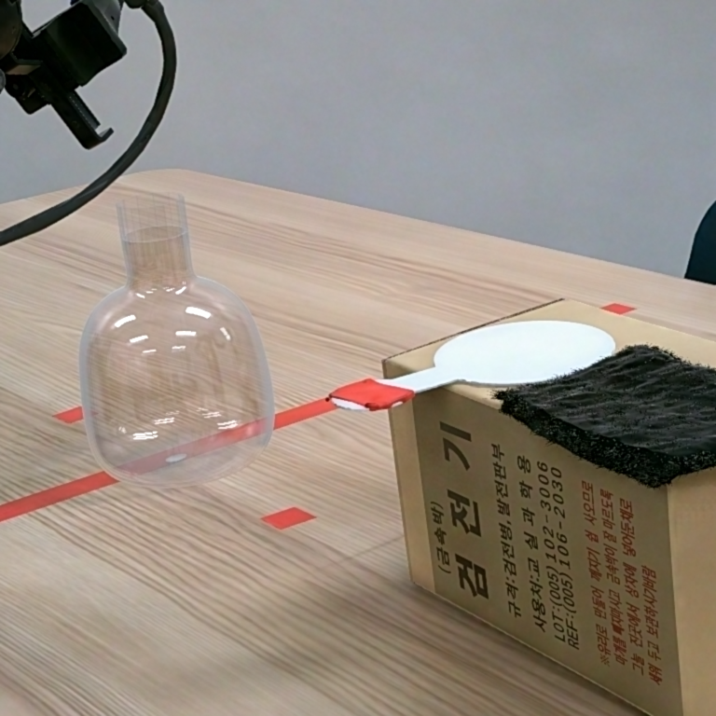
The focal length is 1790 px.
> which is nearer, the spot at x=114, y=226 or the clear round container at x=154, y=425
the clear round container at x=154, y=425
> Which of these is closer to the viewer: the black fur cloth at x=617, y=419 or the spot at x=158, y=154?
the black fur cloth at x=617, y=419
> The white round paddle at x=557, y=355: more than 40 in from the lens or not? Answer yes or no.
no
